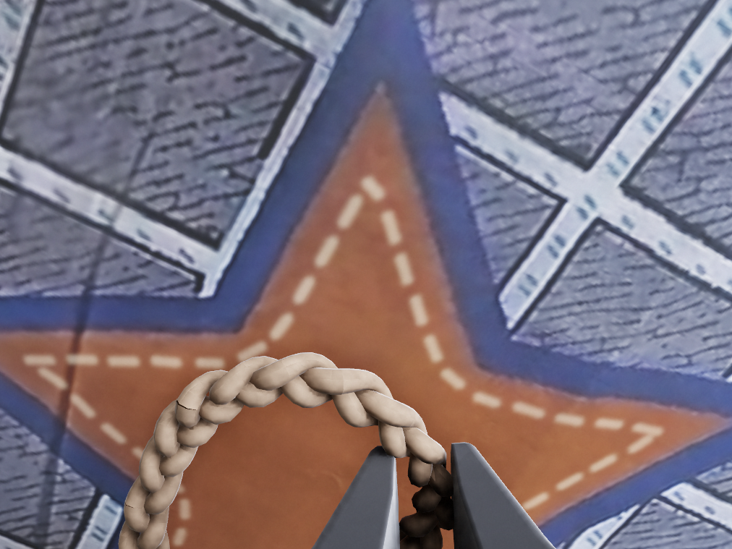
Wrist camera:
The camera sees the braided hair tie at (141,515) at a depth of 111 mm.
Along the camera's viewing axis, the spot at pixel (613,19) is 105 mm out.
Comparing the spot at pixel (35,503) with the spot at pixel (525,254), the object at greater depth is the spot at pixel (35,503).
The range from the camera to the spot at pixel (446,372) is 134 mm.
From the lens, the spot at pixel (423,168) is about 117 mm away.
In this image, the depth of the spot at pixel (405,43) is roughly 107 mm.
